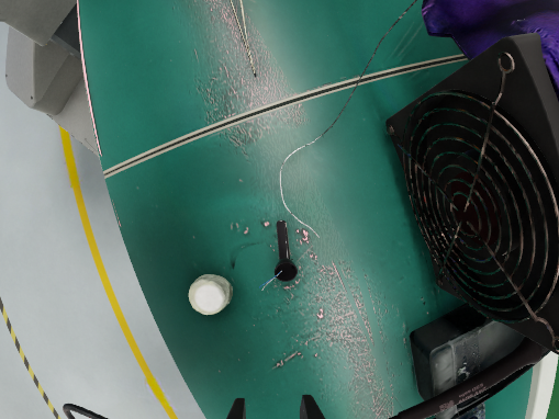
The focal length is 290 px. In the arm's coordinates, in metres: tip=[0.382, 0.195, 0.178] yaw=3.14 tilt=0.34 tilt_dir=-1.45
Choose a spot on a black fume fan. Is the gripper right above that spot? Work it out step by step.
Black fume fan: pixel (503, 102)
Spot straight below the gripper: (274, 318)
Offset right in the picture ≈ 0.078 m
Offset up in the picture ≈ 0.109 m
Picture right, in the arm's axes = (cos(yaw), sin(yaw)) = (cos(3.14), sin(3.14)) = (-1.000, 0.002)
Picture up, in the arm's axes = (-sin(yaw), cos(yaw)) = (-0.002, -1.000)
Move = offset right * picture right + offset up * picture up = 0.078 * (-1.000, 0.002) + 0.109 * (-0.002, -1.000) = (-0.078, -0.109) m
New position = tip + move = (0.382, 0.195) + (-0.078, -0.109) = (0.304, 0.086) m
Distance to move = sqrt((-0.078)^2 + (-0.109)^2) = 0.134 m
Lined up (within 0.02 m)? 0.134 >= 0.02, so no
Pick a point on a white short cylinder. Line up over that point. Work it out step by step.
White short cylinder: pixel (214, 299)
Spot straight below the gripper: (274, 318)
Offset right in the picture ≈ -0.035 m
Offset up in the picture ≈ 0.016 m
Picture right, in the arm's axes = (cos(yaw), sin(yaw)) = (cos(3.14), sin(3.14)) = (-1.000, 0.002)
Picture up, in the arm's axes = (-sin(yaw), cos(yaw)) = (-0.002, -1.000)
Move = offset right * picture right + offset up * picture up = -0.035 * (-1.000, 0.002) + 0.016 * (-0.002, -1.000) = (0.035, -0.016) m
New position = tip + move = (0.382, 0.195) + (0.035, -0.016) = (0.417, 0.179) m
Distance to move = sqrt(0.035^2 + (-0.016)^2) = 0.038 m
Already lined up (within 0.02 m)? 0.038 >= 0.02, so no
